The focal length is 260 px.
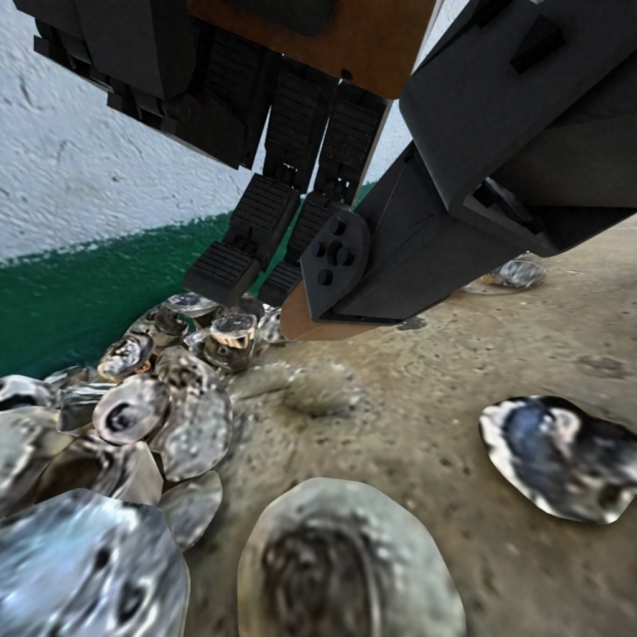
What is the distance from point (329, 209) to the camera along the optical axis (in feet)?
0.48

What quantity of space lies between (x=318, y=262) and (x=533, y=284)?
0.23 meters

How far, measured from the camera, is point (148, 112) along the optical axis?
96 millimetres

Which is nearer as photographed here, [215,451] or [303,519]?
[303,519]

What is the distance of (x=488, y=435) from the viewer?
9.4 centimetres

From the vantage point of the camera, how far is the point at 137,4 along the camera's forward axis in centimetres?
6.5

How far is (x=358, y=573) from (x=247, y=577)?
0.100ft

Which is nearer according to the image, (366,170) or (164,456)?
(164,456)

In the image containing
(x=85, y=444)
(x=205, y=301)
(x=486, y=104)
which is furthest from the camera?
(x=205, y=301)

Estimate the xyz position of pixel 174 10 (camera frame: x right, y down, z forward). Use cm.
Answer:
(-3.9, -8.4, 7.1)

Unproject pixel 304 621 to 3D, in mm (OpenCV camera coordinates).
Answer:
(-3, 73, 62)

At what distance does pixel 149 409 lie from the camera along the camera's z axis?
0.377 feet

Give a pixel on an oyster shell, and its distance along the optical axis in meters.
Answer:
[562,471], 0.084 meters

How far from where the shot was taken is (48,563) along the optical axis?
0.06 m

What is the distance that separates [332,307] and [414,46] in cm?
8.3

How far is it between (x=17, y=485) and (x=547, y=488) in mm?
187

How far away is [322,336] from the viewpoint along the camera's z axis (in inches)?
3.61

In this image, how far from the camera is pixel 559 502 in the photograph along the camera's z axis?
75 mm
